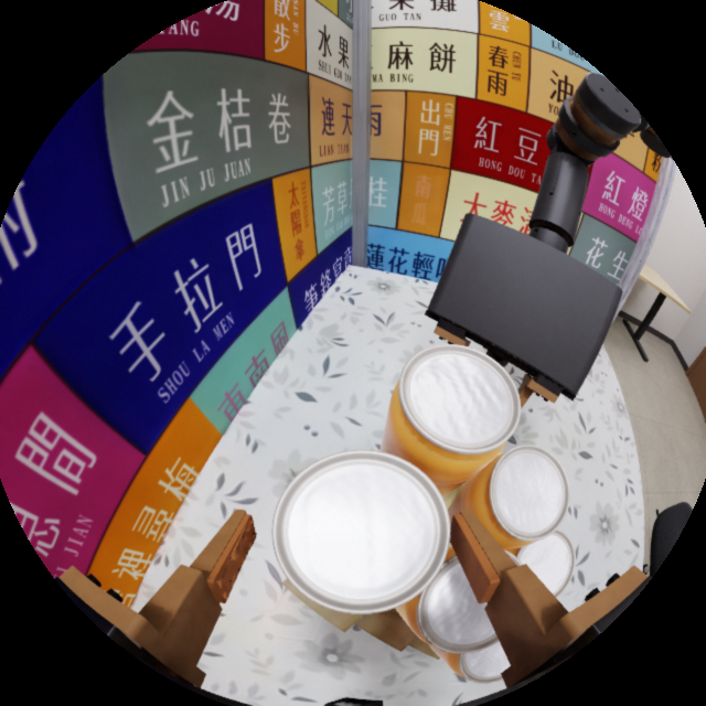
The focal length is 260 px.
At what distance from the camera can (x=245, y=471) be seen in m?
0.278

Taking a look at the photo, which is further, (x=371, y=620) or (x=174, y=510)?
(x=174, y=510)

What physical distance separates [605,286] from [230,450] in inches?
16.64

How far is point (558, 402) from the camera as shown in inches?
13.31

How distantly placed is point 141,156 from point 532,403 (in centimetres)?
55.9

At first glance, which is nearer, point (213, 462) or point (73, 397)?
point (73, 397)

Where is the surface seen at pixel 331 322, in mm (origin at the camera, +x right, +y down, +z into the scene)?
(-39, -56, 469)

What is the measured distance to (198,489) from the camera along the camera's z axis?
0.254m

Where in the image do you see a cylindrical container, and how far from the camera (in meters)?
[378,532], 0.072 meters

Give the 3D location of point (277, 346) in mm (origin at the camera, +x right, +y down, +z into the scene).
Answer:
(-124, -10, 411)

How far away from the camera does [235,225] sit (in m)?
0.249

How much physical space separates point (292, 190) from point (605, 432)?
657 millimetres

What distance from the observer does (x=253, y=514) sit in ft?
0.793

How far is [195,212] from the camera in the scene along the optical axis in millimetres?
190

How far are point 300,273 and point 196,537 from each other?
424 mm

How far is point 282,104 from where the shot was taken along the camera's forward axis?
0.700 ft

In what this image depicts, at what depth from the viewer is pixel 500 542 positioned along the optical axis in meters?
0.101

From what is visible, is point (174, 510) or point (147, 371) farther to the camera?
point (174, 510)
